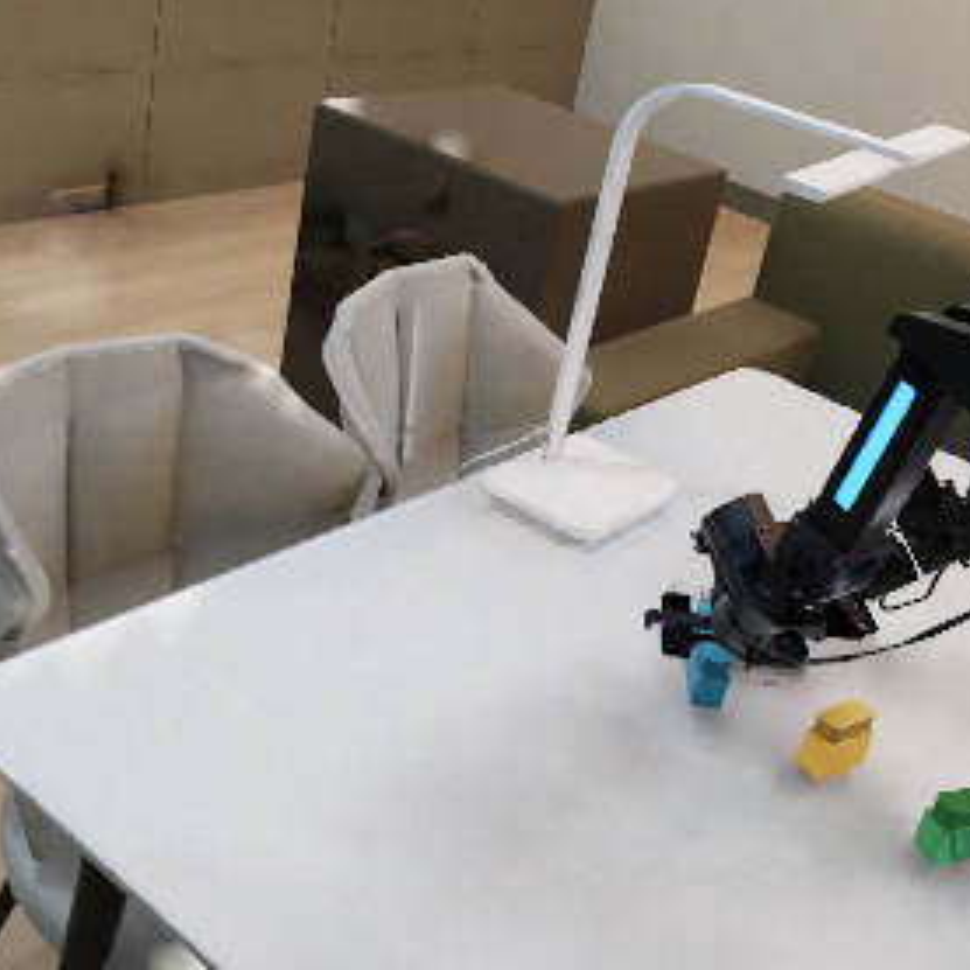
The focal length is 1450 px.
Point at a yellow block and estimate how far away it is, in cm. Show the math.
Pixel: (828, 737)
Edge pixels: (823, 780), (850, 701)
Size in the image = √((850 - 823)² + (780 - 701)²) = 83 px
Real size ≈ 7.7 cm
Depth = focal length · real size / size in the image = 1450 · 7.7 / 83 = 134.5 cm
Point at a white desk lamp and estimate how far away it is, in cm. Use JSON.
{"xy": [583, 485], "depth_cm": 174.8}
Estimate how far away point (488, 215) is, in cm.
262.2
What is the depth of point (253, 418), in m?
1.672
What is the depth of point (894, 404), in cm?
110.8
